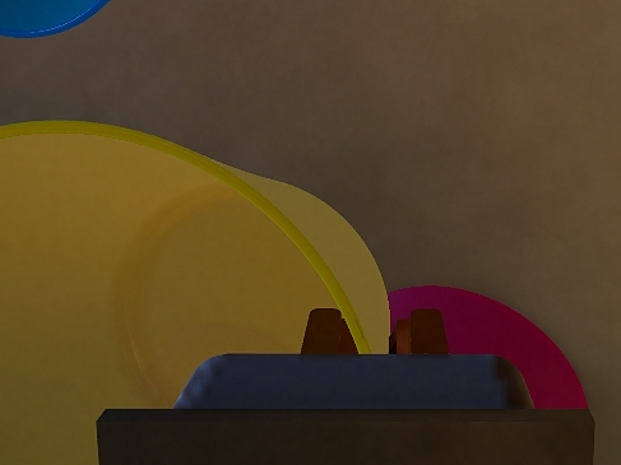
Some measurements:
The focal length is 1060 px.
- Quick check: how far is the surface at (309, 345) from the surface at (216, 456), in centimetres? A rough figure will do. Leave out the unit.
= 8
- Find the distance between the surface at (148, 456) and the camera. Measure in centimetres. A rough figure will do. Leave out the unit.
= 6
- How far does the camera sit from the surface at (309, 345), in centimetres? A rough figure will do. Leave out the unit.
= 14
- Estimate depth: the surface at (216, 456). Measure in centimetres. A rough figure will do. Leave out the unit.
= 6
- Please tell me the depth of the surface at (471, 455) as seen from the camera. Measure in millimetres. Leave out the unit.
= 57
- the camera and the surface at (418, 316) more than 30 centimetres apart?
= no
